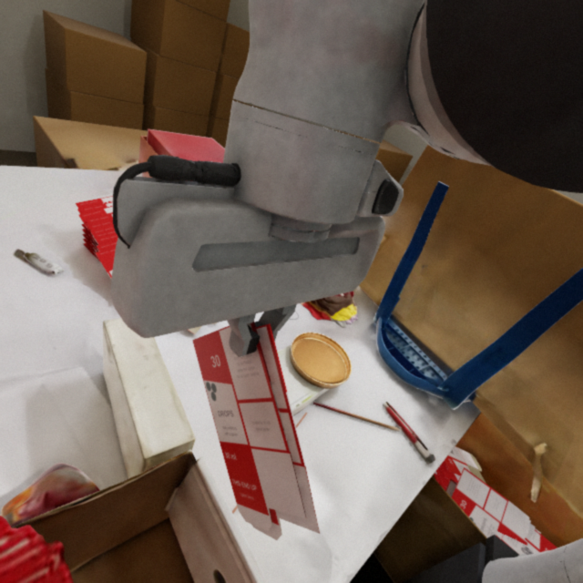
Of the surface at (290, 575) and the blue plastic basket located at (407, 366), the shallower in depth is the surface at (290, 575).
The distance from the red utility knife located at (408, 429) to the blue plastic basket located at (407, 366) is 0.195 metres.
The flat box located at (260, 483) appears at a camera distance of 0.283 metres.
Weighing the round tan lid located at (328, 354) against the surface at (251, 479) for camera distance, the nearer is the surface at (251, 479).
